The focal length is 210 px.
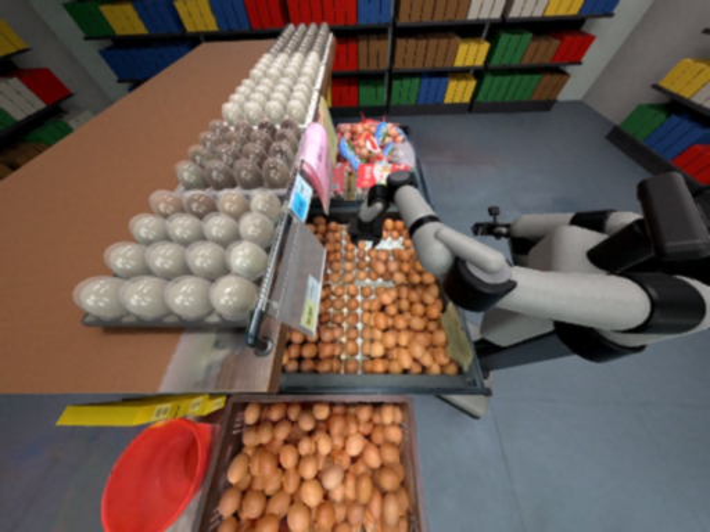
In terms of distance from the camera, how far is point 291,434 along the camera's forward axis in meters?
0.55

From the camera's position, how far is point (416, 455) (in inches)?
18.03

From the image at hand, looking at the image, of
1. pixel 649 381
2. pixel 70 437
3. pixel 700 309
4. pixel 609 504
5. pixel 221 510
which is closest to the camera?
pixel 700 309

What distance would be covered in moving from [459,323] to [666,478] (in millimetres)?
1582

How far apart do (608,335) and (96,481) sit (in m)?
2.14

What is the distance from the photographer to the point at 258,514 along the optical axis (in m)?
0.45

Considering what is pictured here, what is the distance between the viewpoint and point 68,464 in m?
1.10

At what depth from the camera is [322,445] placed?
507 mm

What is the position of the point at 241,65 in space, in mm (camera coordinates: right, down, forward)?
(-417, -740, 759)

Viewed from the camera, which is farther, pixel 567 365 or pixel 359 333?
pixel 567 365

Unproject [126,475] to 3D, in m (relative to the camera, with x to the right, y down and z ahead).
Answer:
(-0.584, 0.538, 0.527)

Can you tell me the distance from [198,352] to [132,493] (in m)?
0.69

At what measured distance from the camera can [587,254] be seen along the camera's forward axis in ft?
1.39

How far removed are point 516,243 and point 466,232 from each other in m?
1.38

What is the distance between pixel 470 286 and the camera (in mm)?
288

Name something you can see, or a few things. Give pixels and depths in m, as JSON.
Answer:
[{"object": "white egg trays", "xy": [359, 358], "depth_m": 0.624}, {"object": "egg tray", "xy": [196, 230], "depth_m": 0.263}, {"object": "plastic basket", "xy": [237, 444], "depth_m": 0.536}, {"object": "pink sign", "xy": [319, 162], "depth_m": 0.370}, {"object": "brown egg", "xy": [325, 521], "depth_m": 0.436}, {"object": "dark grey display bin", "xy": [334, 384], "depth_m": 0.529}]

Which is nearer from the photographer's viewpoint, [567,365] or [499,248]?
[567,365]

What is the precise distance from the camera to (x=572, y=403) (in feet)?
3.89
